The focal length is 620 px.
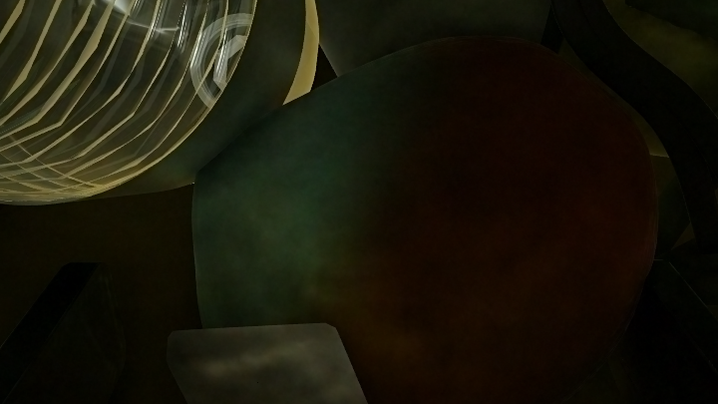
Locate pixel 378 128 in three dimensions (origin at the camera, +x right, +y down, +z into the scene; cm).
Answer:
(0.3, -1.0, 8.8)

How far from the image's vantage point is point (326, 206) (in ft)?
0.286

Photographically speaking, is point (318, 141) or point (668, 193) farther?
point (668, 193)

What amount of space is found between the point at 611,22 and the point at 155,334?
4.00 inches

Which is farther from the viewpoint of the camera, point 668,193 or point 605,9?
point 668,193

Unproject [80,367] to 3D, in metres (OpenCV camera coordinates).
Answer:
(-0.041, 0.024, 0.091)

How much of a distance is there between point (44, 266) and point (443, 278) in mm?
100

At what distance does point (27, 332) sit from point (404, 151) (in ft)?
0.185

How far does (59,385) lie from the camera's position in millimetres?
85

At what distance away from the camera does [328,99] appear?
97mm

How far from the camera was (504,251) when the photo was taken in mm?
81

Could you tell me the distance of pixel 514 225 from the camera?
8.1cm

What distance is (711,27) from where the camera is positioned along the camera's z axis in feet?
0.370

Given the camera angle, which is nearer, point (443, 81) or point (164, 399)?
point (443, 81)

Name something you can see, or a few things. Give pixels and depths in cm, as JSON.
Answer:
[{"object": "dark strap", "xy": [588, 33], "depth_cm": 9.9}]

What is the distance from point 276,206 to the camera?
0.300 feet

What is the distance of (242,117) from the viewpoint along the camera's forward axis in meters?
0.094
